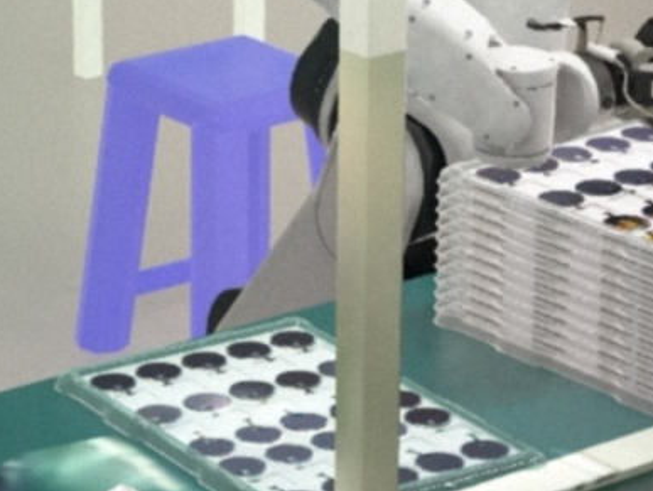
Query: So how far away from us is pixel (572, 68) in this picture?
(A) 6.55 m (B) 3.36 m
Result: (B) 3.36 m
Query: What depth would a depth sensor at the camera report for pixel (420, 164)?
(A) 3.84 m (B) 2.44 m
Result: (A) 3.84 m
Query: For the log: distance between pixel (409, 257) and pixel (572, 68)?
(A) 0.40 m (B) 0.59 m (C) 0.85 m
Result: (C) 0.85 m
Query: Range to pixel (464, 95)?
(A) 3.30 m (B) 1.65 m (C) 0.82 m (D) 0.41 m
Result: (A) 3.30 m
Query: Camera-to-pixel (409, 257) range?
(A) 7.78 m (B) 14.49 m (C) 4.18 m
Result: (C) 4.18 m
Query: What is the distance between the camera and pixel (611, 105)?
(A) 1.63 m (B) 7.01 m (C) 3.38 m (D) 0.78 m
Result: (C) 3.38 m
